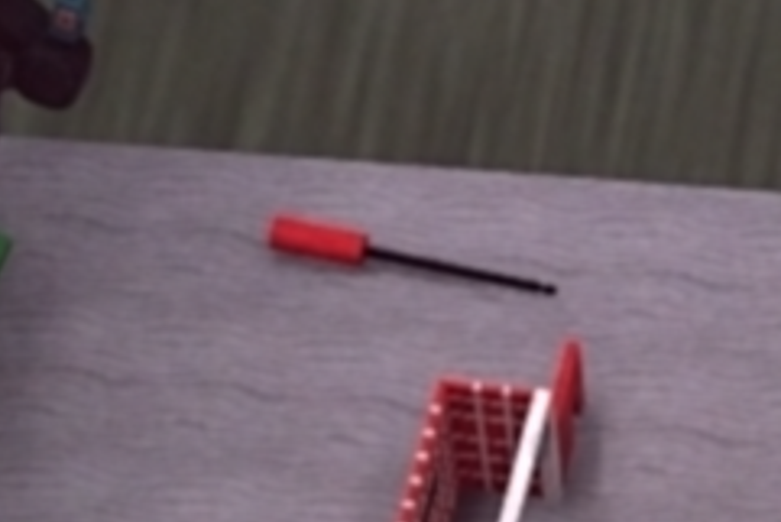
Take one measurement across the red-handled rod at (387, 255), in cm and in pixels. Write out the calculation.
Physical size: about 12.4 cm
Opposite edges: (269, 231), (557, 291)
Size in pixels = sqrt((557 - 269)^2 + (291 - 231)^2) = 294 px
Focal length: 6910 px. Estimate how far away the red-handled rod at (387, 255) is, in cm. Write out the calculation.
Depth = focal length * physical size / size in pixels = 6910 * 12.4 / 294 = 291.4 cm
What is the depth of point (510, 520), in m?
2.727
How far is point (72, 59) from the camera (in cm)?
274.6
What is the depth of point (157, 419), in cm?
285.4
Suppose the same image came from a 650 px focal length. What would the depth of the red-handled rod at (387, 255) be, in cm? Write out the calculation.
Depth = focal length * physical size / size in pixels = 650 * 12.4 / 294 = 27.4 cm
